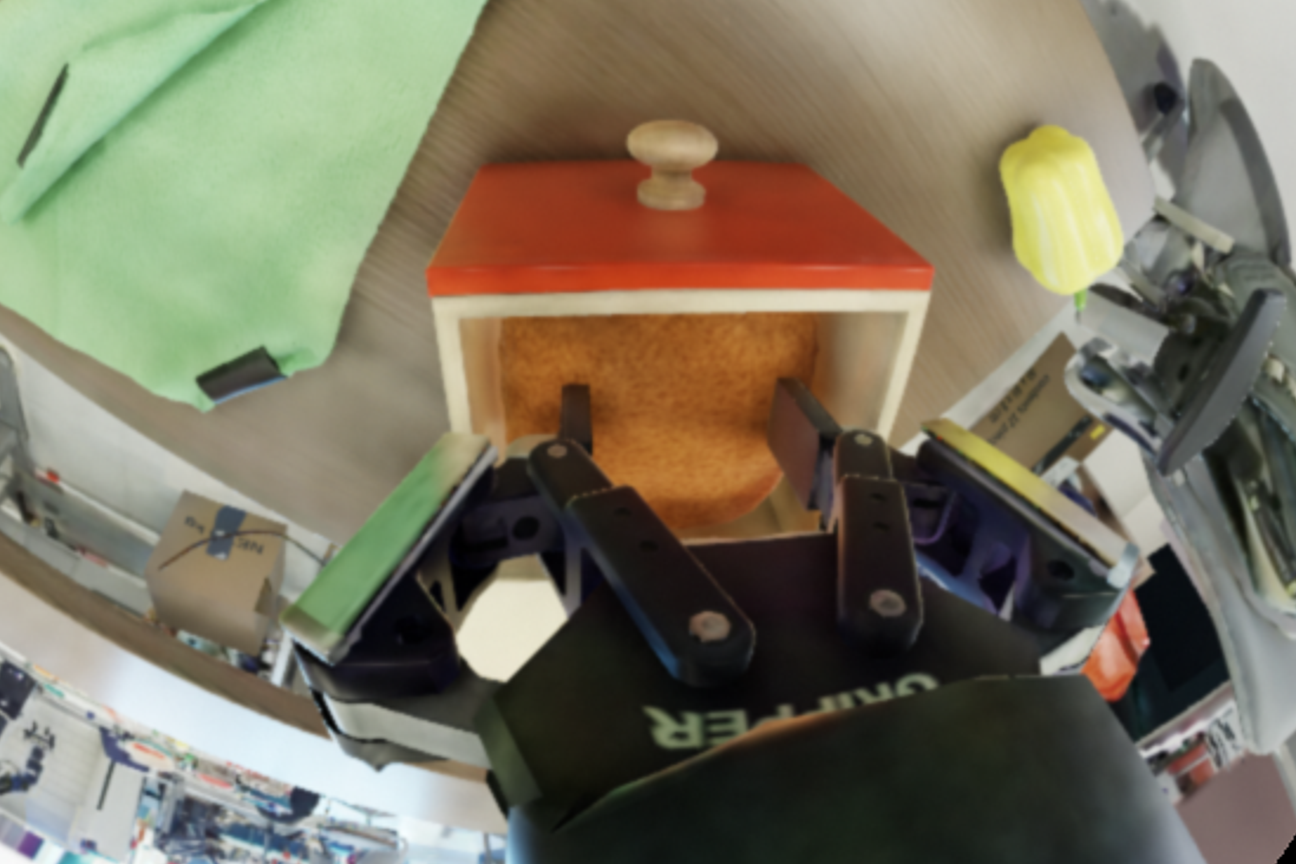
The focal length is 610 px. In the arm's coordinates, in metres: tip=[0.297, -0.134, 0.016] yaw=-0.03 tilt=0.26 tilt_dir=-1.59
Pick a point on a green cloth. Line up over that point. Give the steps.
Green cloth: at (246, 27)
Spot straight below the gripper: (655, 300)
Offset right in the picture ~ -0.136 m
Offset up in the picture ~ 0.108 m
Picture right, in the arm's axes = (cos(yaw), sin(yaw)) = (cos(-0.03), sin(-0.03)) = (1.000, -0.030)
Picture up, in the arm's axes = (-sin(yaw), cos(yaw)) = (0.030, 1.000)
Move = offset right * picture right + offset up * picture up = -0.136 * (1.000, -0.030) + 0.108 * (0.030, 1.000) = (-0.133, 0.112) m
Goal = tip + move = (0.297, -0.134) + (-0.133, 0.112) = (0.164, -0.022) m
Distance to move = sqrt((-0.133)**2 + 0.112**2) = 0.174 m
Lined up before the move (within 0.02 m)? 0.174 >= 0.02, so no
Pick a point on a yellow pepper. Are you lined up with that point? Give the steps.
Yellow pepper: at (1056, 232)
Spot straight below the gripper: (655, 300)
Offset right in the picture ~ 0.147 m
Offset up in the picture ~ 0.046 m
Picture right, in the arm's axes = (cos(yaw), sin(yaw)) = (cos(-0.03), sin(-0.03)) = (1.000, -0.030)
Picture up, in the arm's axes = (-sin(yaw), cos(yaw)) = (0.030, 1.000)
Move = offset right * picture right + offset up * picture up = 0.147 * (1.000, -0.030) + 0.046 * (0.030, 1.000) = (0.148, 0.042) m
Goal = tip + move = (0.297, -0.134) + (0.148, 0.042) = (0.445, -0.092) m
Distance to move = sqrt(0.148**2 + 0.042**2) = 0.154 m
Lined up (within 0.02 m)? 0.154 >= 0.02, so no
